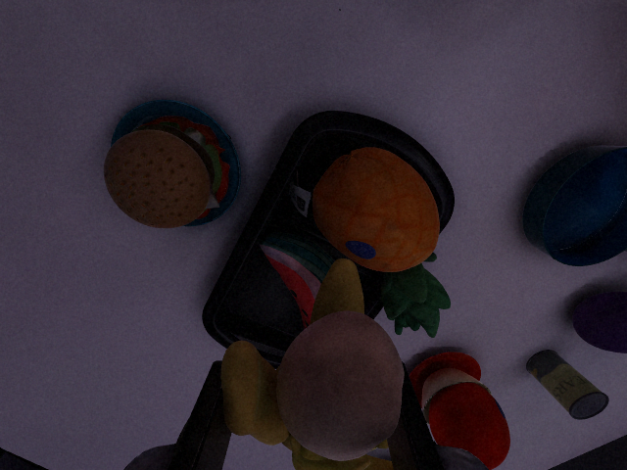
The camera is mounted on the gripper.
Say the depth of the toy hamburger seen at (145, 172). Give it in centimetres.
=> Approximately 16.6 cm.
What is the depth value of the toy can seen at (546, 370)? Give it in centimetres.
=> Approximately 33.5 cm.
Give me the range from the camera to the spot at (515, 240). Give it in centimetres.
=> Approximately 28.5 cm.
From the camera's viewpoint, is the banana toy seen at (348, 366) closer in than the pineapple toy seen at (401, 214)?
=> Yes.
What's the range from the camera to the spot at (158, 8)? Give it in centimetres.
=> Approximately 18.9 cm.
